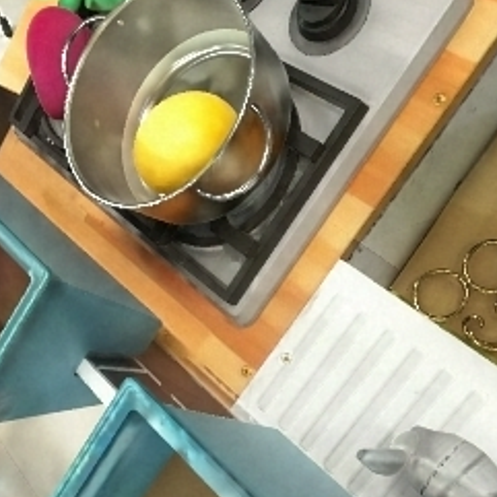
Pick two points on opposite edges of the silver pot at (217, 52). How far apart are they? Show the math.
Real size ~ 13.7 cm
Edges: (113, 9), (232, 210)
Size in pixels = sqrt((232 - 113)**2 + (210 - 9)**2) = 234 px
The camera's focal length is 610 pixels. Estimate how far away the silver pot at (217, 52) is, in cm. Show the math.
Distance from the camera = focal length * real size / size in pixels = 610 * 13.7 / 234 = 35.7 cm
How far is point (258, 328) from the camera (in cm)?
38.5
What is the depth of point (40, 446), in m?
1.308
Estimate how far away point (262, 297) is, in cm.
37.8
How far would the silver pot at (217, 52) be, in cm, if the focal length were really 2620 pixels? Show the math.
Distance from the camera = focal length * real size / size in pixels = 2620 * 13.7 / 234 = 153.4 cm
